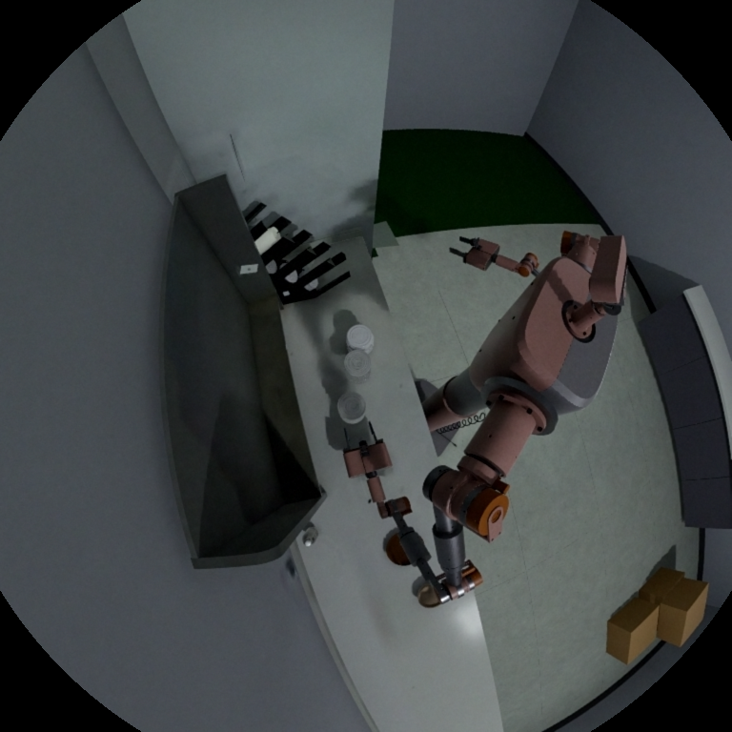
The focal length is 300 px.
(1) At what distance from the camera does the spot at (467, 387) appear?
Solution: about 35.2 in
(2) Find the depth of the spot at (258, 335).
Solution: about 41.4 in
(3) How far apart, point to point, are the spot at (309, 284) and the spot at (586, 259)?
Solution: about 38.9 in
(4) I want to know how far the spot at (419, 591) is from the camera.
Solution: about 34.1 in
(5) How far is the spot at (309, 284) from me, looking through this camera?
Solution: about 45.6 in
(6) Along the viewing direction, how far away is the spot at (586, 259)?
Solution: about 22.7 in
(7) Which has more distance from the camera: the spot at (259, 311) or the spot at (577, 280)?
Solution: the spot at (259, 311)
